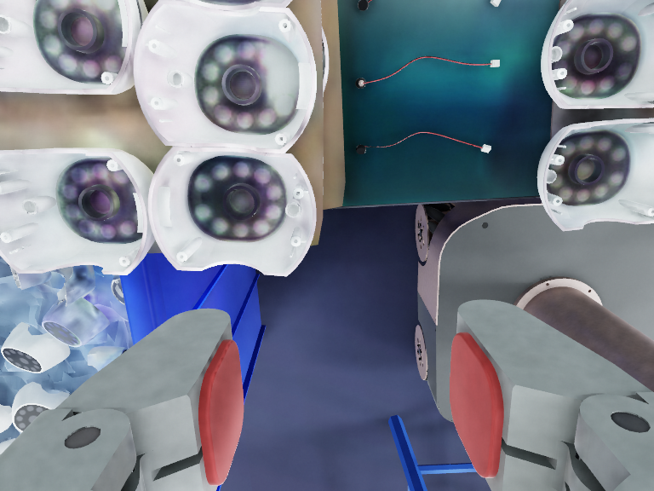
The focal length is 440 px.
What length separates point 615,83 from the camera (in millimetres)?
273

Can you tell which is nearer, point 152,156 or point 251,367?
point 152,156

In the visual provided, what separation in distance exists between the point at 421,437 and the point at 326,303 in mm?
509

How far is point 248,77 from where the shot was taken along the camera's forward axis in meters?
0.23

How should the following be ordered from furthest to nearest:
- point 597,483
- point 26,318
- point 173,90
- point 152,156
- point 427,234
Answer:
1. point 427,234
2. point 26,318
3. point 152,156
4. point 173,90
5. point 597,483

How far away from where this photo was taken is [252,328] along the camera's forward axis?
105.5cm

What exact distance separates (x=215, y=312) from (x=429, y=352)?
94.0cm

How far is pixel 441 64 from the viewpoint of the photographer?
275mm

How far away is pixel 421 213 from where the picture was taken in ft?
3.30

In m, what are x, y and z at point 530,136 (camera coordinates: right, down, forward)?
(0.135, -0.072, 0.288)

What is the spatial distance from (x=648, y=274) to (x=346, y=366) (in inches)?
29.15

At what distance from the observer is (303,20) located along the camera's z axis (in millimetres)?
224

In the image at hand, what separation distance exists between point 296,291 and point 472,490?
0.84 m

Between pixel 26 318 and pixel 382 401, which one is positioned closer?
pixel 26 318

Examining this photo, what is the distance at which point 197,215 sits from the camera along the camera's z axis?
248 millimetres

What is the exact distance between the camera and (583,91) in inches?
10.79

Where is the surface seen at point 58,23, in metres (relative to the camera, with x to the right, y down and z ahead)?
(-0.132, -0.109, 0.214)

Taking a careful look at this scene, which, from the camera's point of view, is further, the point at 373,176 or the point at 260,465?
the point at 260,465

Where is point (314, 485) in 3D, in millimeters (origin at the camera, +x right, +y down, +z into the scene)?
(-38, 733, 1334)

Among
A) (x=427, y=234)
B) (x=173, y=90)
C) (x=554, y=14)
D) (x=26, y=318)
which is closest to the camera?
(x=173, y=90)

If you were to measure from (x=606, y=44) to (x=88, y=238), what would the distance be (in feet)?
1.07

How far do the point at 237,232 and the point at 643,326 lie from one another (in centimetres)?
99.5

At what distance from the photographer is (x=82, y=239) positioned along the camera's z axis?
0.826ft
